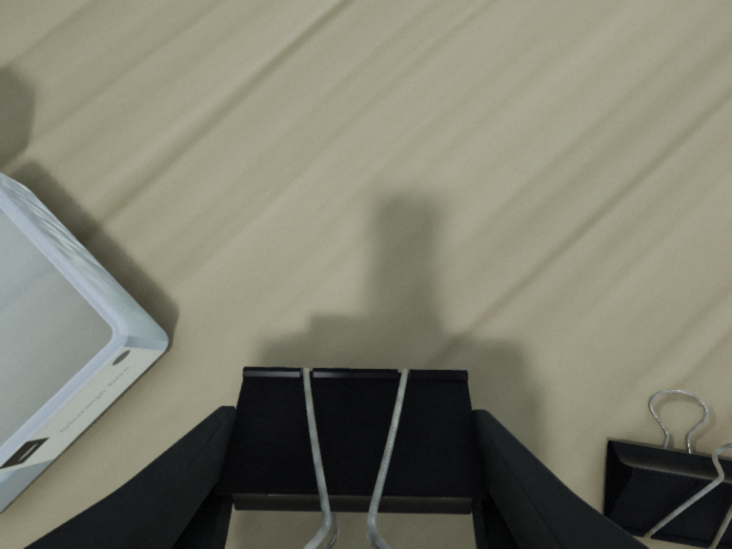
Question: Let me know the depth of pixel (483, 473). Measure in inches. Format: JSON
Answer: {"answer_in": 3.7}

Question: Camera-to-pixel (631, 520) range? Measure in inches. Format: JSON
Answer: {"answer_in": 6.7}

Question: Ranking pixel (127, 535) and the black binder clip located at (405, 467) by distance from the camera, which comes out farther? Format: JSON
Answer: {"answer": "black binder clip located at (405, 467)"}

Question: If you measured from the camera, would pixel (321, 423) or pixel (74, 420) be closer? Format: JSON
Answer: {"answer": "pixel (321, 423)"}

Question: Camera-to-pixel (125, 357) range? Measure in inches. Format: JSON
Answer: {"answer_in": 6.4}

Question: How much distance separates the camera from pixel (469, 468)? Measure in inches. Format: JSON
Answer: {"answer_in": 3.7}

Question: What is the Euclidean distance between pixel (321, 423) and the black binder clip located at (405, 467)? Measure in inches. Format: JSON
Answer: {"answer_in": 0.8}

Question: Next, the distance between pixel (74, 420) and pixel (125, 357). Measure in inches. Format: JSON
Answer: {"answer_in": 1.2}

